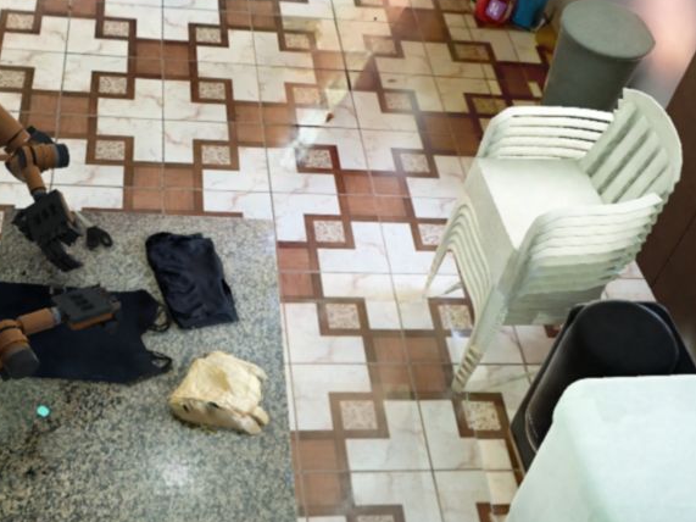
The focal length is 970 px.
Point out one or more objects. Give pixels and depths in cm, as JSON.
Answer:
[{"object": "folded black garment", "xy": [185, 296], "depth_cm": 294.2}, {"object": "folded beige garment", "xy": [228, 378], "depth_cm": 273.2}]

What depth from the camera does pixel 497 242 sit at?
3.525 meters

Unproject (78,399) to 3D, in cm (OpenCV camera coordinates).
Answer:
(-74.6, 38.3, 265.9)

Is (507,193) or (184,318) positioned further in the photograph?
(507,193)

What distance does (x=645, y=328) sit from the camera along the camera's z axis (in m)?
3.249

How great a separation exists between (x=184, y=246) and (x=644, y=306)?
5.140ft

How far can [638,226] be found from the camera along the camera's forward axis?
133.72 inches

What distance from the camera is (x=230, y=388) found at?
272.3 cm

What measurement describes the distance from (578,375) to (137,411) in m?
1.452

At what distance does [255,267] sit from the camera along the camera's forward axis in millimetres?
3106

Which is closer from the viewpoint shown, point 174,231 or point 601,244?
point 174,231

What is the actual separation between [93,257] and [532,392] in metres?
1.677

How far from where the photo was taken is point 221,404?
2674 mm

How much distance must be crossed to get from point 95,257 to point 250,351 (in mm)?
592

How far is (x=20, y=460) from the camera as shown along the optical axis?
98.54 inches

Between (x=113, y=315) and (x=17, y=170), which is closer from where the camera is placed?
(x=113, y=315)

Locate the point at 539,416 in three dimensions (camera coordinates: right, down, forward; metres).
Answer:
(0.684, 0.556, 3.486)

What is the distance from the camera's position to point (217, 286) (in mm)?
2992
